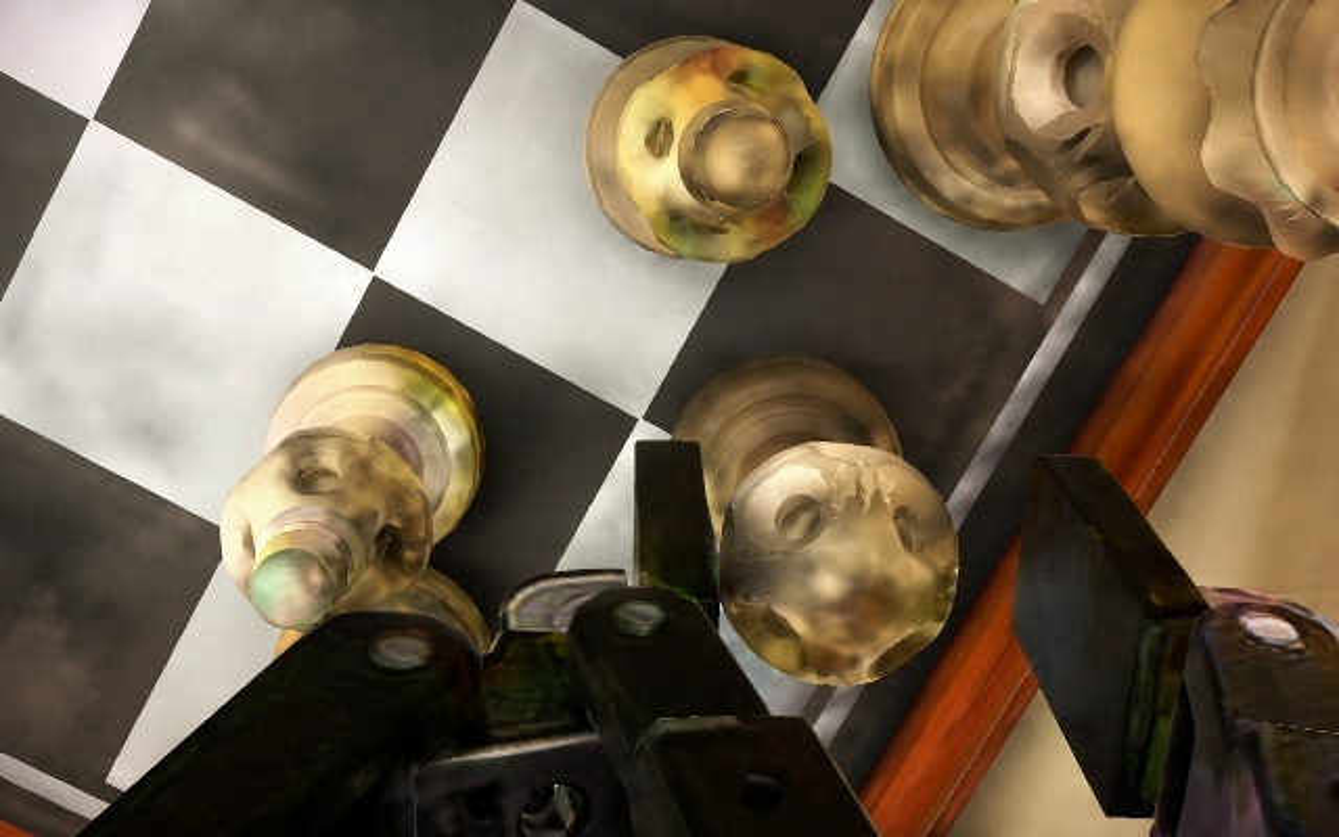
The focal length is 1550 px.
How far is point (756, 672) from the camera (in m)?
0.214
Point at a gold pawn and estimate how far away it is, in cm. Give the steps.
Location: (691, 178)
Edges: (676, 259), (737, 44)
Span in the image = √((737 - 676)² + (259 - 44)²) = 223 px
True span ≈ 2.2 cm
Depth = focal length × true span / span in the image = 1550 × 2.2 / 223 = 15.3 cm
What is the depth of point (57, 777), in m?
0.211
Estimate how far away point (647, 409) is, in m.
0.207
